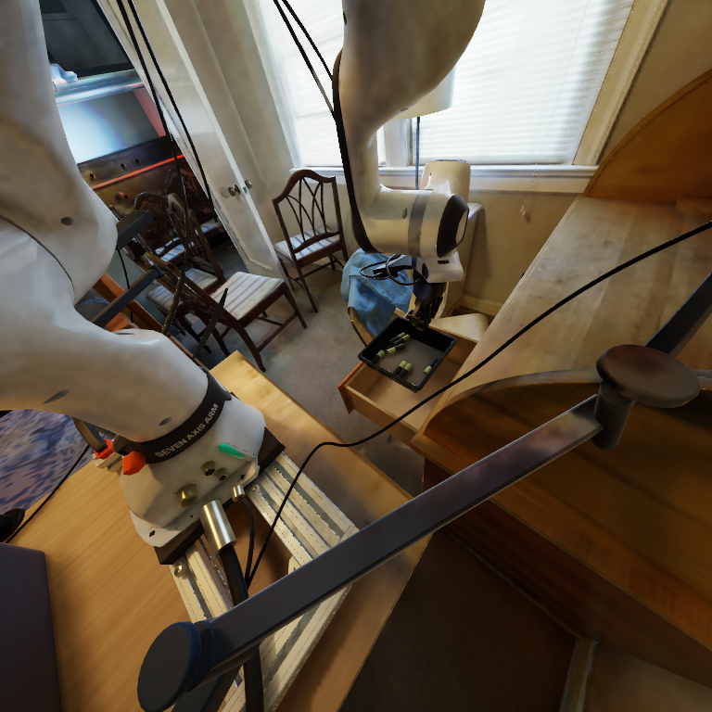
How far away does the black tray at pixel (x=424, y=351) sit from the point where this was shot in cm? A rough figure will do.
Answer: 63 cm
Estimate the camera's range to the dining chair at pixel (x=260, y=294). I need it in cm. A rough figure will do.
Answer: 156 cm
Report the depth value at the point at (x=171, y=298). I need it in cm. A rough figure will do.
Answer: 172 cm
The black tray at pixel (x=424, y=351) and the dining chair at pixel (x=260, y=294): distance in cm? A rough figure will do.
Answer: 126 cm
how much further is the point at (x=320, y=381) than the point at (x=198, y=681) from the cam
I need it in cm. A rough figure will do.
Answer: 147 cm
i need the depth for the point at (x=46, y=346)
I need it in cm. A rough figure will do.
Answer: 17 cm
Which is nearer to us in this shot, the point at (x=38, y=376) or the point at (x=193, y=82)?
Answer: the point at (x=38, y=376)
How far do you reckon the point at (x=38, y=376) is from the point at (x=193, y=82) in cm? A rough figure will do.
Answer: 183 cm
